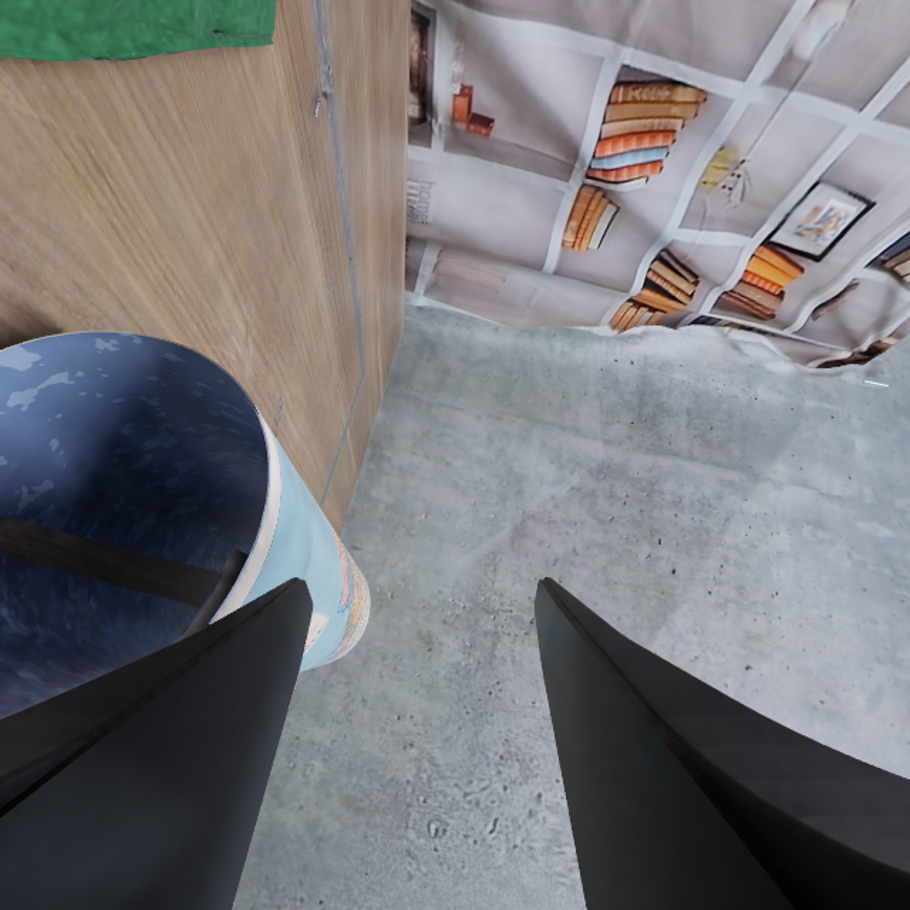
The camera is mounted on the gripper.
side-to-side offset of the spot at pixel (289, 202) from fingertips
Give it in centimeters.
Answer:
It comes to 10.7 centimeters left.
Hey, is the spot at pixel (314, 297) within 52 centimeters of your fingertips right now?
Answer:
yep
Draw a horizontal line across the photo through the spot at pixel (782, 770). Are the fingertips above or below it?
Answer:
The fingertips appear above the spot at pixel (782, 770) in the photo.
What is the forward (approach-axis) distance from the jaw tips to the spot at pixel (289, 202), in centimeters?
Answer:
31.5 centimeters from the fingertips.
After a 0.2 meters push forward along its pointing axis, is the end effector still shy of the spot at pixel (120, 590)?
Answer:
nope
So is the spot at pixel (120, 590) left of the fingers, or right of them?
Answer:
I'm going with left.
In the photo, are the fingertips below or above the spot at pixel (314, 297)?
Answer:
The fingertips appear below the spot at pixel (314, 297) in the photo.
